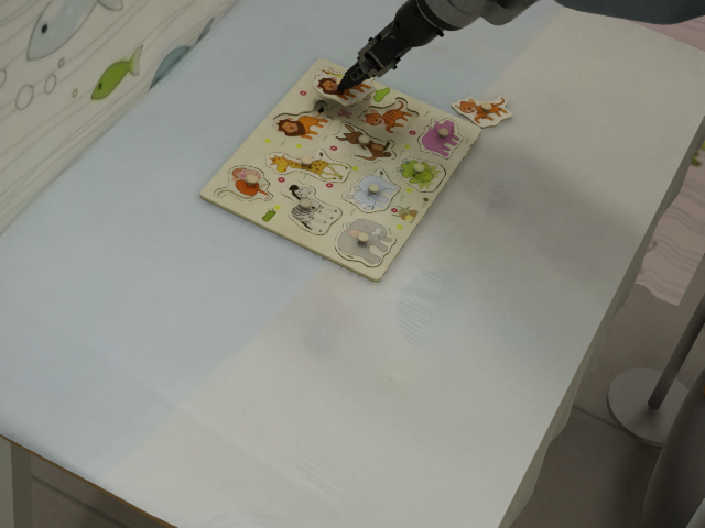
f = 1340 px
**Question:** How far away does the wooden puzzle board at (314, 116) sit from the point where this was shot?
**Answer:** 1.55 meters

**Question:** How far off is point (356, 92) from whoever took this picture?
**Answer:** 1.53 meters

**Question:** What's the range from the camera to point (574, 416)?
**Answer:** 2.27 meters

